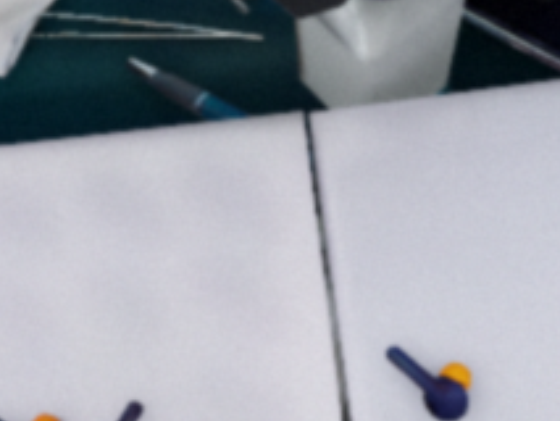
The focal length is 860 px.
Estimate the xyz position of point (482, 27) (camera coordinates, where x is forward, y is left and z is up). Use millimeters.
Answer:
(448, -104, 95)

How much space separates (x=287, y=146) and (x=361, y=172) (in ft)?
0.113

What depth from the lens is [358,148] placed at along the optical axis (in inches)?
14.64

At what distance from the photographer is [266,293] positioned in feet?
1.162

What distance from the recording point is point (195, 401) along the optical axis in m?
0.340

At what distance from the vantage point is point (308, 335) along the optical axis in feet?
1.139

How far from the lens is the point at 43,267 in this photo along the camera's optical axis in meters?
0.364

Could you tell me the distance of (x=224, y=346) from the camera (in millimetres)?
347

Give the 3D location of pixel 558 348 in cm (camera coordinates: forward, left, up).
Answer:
(33.9, -10.4, -5.1)

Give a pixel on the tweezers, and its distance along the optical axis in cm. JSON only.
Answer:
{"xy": [159, 38], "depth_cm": 45.7}

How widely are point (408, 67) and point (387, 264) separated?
91 mm

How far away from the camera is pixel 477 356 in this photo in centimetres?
34.0

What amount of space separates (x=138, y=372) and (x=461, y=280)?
0.437 ft

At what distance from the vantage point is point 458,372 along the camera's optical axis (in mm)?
327
